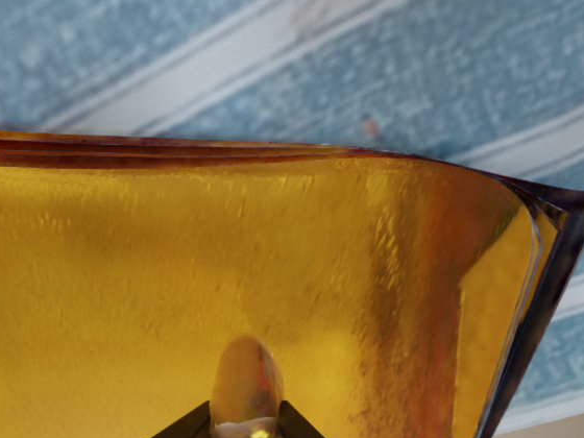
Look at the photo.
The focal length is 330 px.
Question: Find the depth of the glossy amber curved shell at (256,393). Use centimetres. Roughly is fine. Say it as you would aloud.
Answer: Eight centimetres

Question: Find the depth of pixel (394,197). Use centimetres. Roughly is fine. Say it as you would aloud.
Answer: Twelve centimetres

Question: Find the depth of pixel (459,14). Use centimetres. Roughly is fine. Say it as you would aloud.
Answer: Eleven centimetres

